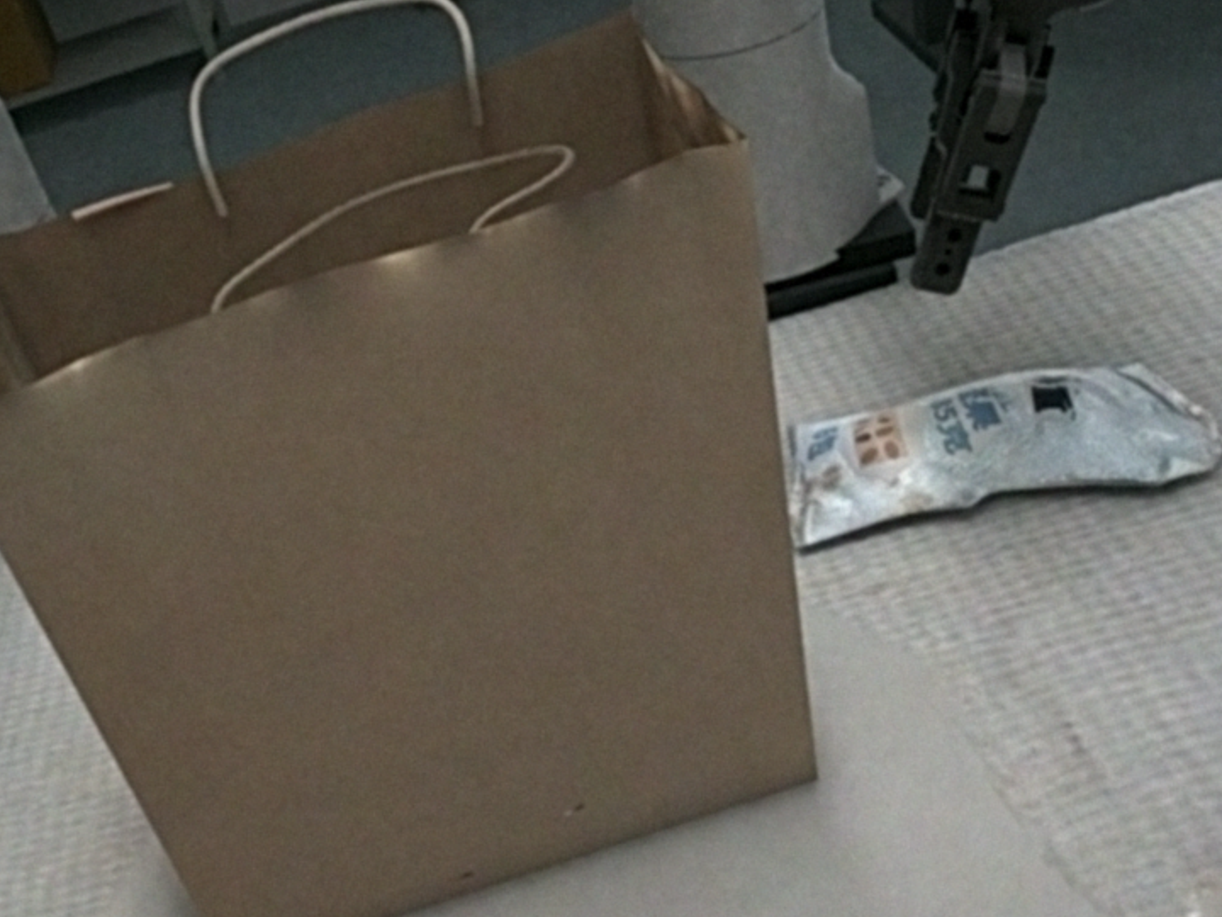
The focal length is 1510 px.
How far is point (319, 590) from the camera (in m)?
0.535
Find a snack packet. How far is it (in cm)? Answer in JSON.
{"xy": [885, 476], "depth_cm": 75.3}
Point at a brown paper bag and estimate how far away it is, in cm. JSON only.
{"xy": [493, 413], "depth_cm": 50.5}
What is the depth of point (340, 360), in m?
0.489
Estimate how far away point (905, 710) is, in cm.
65.4
